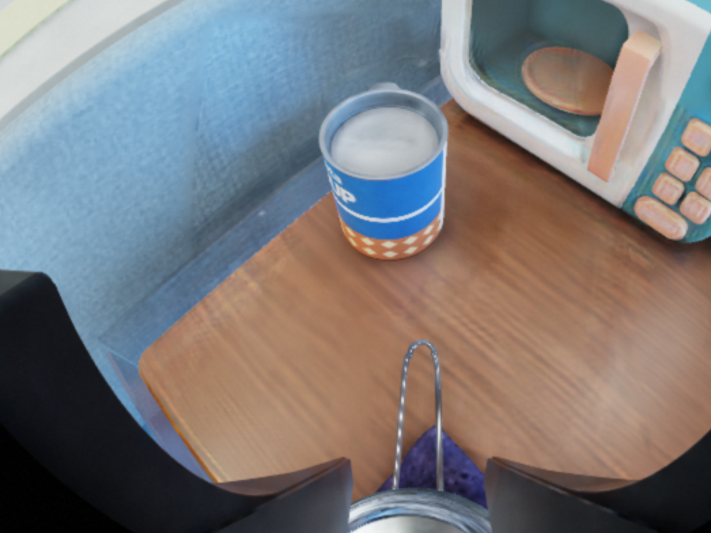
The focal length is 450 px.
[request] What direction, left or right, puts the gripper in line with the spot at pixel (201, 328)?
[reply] left
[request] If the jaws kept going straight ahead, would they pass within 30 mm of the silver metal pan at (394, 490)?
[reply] no
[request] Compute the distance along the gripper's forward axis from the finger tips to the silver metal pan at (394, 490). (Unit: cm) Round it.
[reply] roughly 4 cm
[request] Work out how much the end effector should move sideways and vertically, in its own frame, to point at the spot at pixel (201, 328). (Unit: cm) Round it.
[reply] left: 13 cm, down: 4 cm
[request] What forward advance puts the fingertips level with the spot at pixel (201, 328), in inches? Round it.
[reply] roughly 5 in
